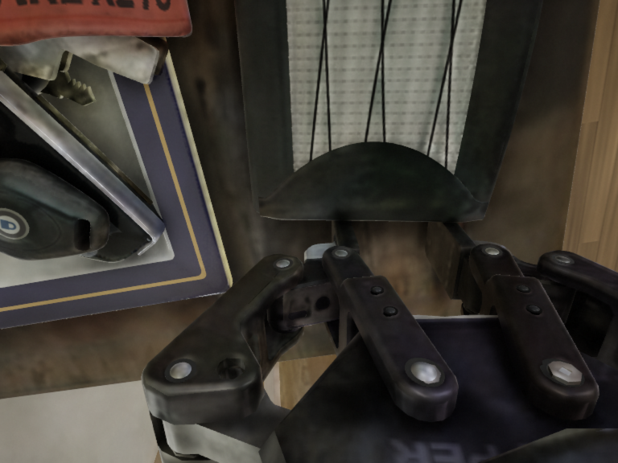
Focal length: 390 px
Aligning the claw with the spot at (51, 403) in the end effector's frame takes 0.266 m to the left and 0.218 m down.
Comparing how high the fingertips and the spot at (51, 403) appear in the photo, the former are higher.
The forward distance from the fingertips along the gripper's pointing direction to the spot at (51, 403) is 0.105 m.
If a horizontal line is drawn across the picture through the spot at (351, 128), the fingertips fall below it.
